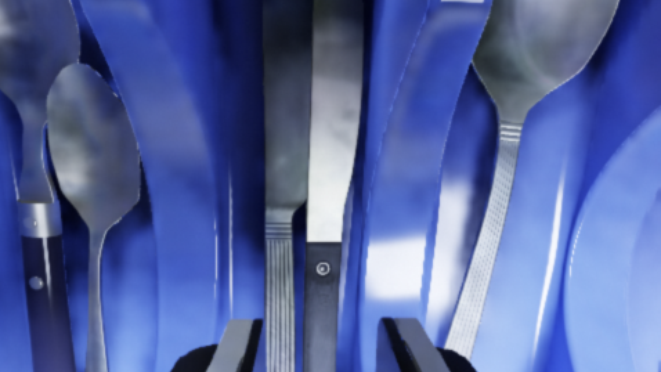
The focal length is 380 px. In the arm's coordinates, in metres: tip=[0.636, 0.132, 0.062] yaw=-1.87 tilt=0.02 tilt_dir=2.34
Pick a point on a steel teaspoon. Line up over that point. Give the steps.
Steel teaspoon: pixel (96, 134)
Where the gripper would land: (317, 273)
Offset right in the picture ≈ -0.068 m
Offset up in the picture ≈ 0.043 m
Picture right, in the arm's axes = (cos(yaw), sin(yaw)) = (cos(-1.87), sin(-1.87)) = (-0.295, -0.956)
Picture up, in the arm's axes = (-sin(yaw), cos(yaw)) = (0.956, -0.295)
Move = offset right × picture right + offset up × picture up = -0.068 × (-0.295, -0.956) + 0.043 × (0.956, -0.295) = (0.061, 0.052) m
Goal = tip + move = (0.636, 0.132) + (0.061, 0.052) = (0.697, 0.184) m
Length of the move = √(0.061² + 0.052²) = 0.080 m
Lined up before moving (within 0.02 m)? 0.080 ≥ 0.02, so no
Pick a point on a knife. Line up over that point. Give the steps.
Knife: pixel (329, 101)
Where the gripper would land: (317, 273)
Offset right in the picture ≈ 0.004 m
Offset up in the picture ≈ 0.052 m
Picture right, in the arm's axes = (cos(yaw), sin(yaw)) = (cos(-1.87), sin(-1.87)) = (-0.295, -0.956)
Picture up, in the arm's axes = (-sin(yaw), cos(yaw)) = (0.956, -0.295)
Move = offset right × picture right + offset up × picture up = 0.004 × (-0.295, -0.956) + 0.052 × (0.956, -0.295) = (0.049, -0.019) m
Goal = tip + move = (0.636, 0.132) + (0.049, -0.019) = (0.685, 0.113) m
Length of the move = √(0.049² + (-0.019)²) = 0.053 m
Lined up before moving (within 0.02 m)? 0.053 ≥ 0.02, so no
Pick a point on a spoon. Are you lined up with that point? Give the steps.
Spoon: pixel (20, 53)
Where the gripper would land: (317, 273)
Offset right in the picture ≈ -0.089 m
Offset up in the picture ≈ 0.067 m
Picture right, in the arm's axes = (cos(yaw), sin(yaw)) = (cos(-1.87), sin(-1.87)) = (-0.295, -0.956)
Picture up, in the arm's axes = (-sin(yaw), cos(yaw)) = (0.956, -0.295)
Move = offset right × picture right + offset up × picture up = -0.089 × (-0.295, -0.956) + 0.067 × (0.956, -0.295) = (0.090, 0.065) m
Goal = tip + move = (0.636, 0.132) + (0.090, 0.065) = (0.726, 0.197) m
Length of the move = √(0.090² + 0.065²) = 0.111 m
Lined up (within 0.02 m)? 0.111 ≥ 0.02, so no
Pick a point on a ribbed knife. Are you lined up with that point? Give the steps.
Ribbed knife: pixel (291, 78)
Where the gripper would land: (317, 273)
Offset right in the picture ≈ -0.008 m
Offset up in the picture ≈ 0.059 m
Picture right, in the arm's axes = (cos(yaw), sin(yaw)) = (cos(-1.87), sin(-1.87)) = (-0.295, -0.956)
Picture up, in the arm's axes = (-sin(yaw), cos(yaw)) = (0.956, -0.295)
Move = offset right × picture right + offset up × picture up = -0.008 × (-0.295, -0.956) + 0.059 × (0.956, -0.295) = (0.059, -0.010) m
Goal = tip + move = (0.636, 0.132) + (0.059, -0.010) = (0.695, 0.122) m
Length of the move = √(0.059² + (-0.010)²) = 0.060 m
Lined up (within 0.02 m)? 0.060 ≥ 0.02, so no
